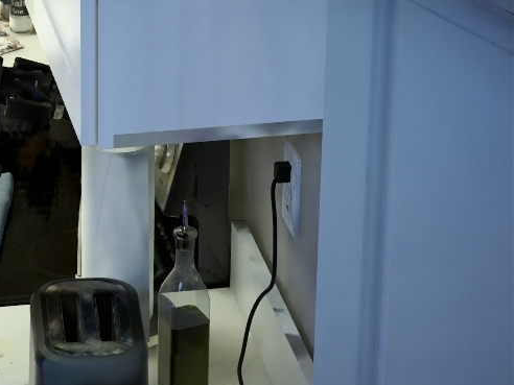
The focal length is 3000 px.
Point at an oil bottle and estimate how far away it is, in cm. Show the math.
Pixel: (179, 315)
Endpoints: (157, 328), (209, 329)
Apparent size = √((209 − 157)² + (329 − 328)²) = 52 px
Real size ≈ 7.2 cm
Distance = focal length × real size ÷ apparent size = 3000 × 7.2 ÷ 52 = 415.4 cm
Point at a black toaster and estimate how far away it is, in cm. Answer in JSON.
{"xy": [93, 328], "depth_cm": 388.8}
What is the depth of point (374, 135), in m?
3.00
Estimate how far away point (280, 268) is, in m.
4.19
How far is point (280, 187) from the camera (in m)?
4.15
